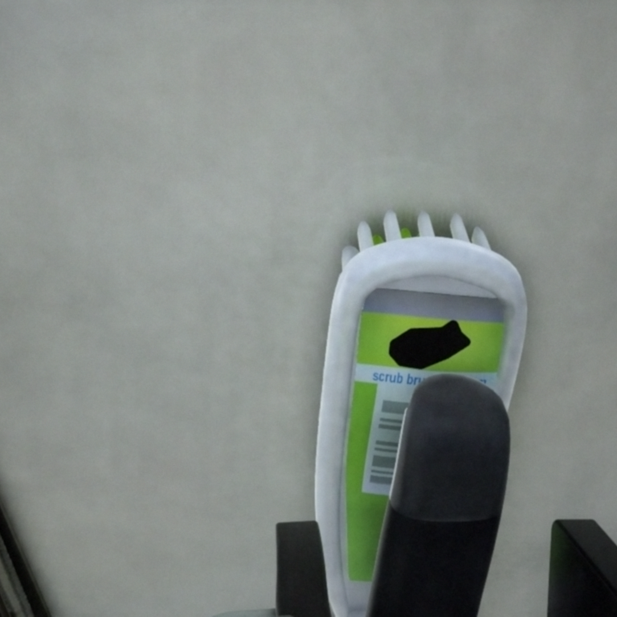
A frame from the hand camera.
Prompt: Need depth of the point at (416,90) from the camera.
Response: about 199 millimeters

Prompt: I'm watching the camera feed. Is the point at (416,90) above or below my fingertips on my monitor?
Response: above

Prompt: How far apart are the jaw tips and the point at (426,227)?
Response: about 72 millimeters

